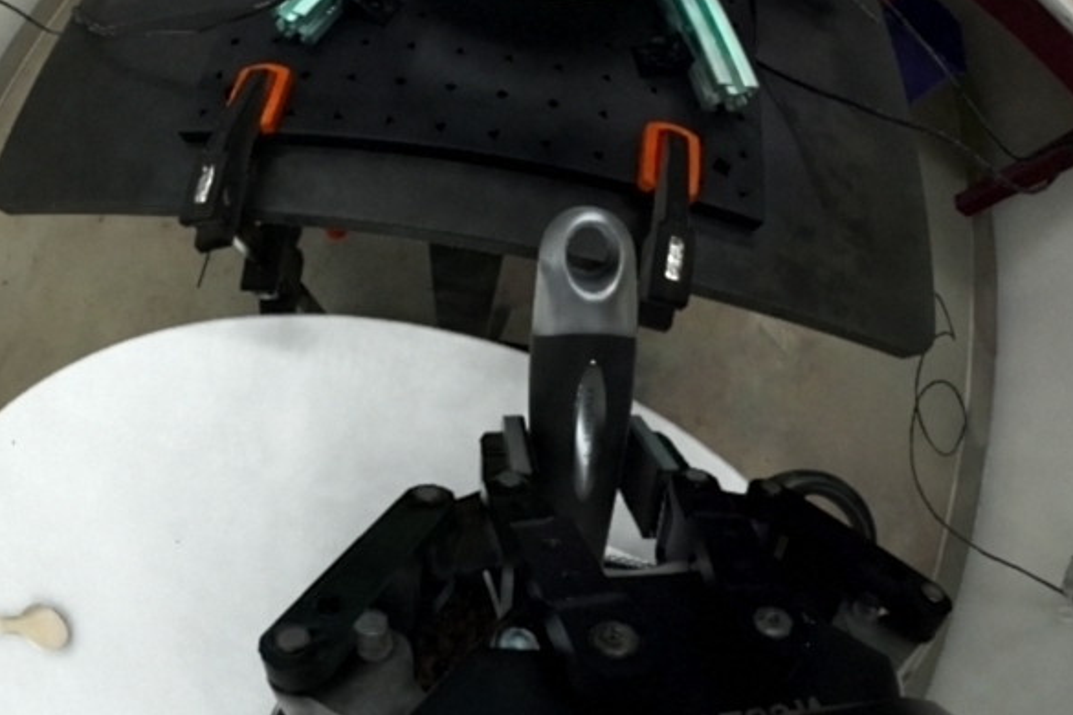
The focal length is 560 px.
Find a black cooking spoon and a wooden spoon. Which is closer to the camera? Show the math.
Black cooking spoon: pixel (582, 380), depth ≈ 14.0 cm
Wooden spoon: pixel (37, 629), depth ≈ 28.9 cm
Depths: 14.0 < 28.9
Closer: black cooking spoon
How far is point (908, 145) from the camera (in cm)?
25.9
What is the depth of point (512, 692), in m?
0.075
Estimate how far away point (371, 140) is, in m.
0.239
